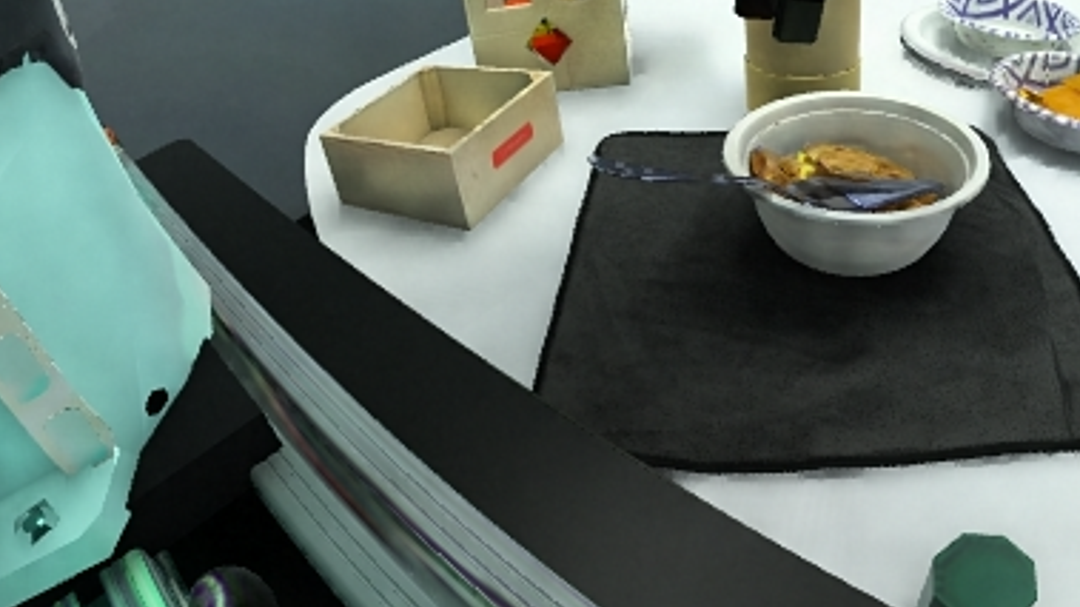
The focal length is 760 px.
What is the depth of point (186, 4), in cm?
144.9
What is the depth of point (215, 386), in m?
0.18
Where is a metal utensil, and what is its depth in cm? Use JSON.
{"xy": [822, 198], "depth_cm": 40.8}
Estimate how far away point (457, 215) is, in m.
0.50
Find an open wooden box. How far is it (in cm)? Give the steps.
Location: (511, 126)
Endpoints: (322, 148), (555, 148)
Span in pixels = 555 - 322 = 233 px
Physical span: about 17.9 cm
Depth = focal length * physical span / span in pixels = 760 * 17.9 / 233 = 58.4 cm
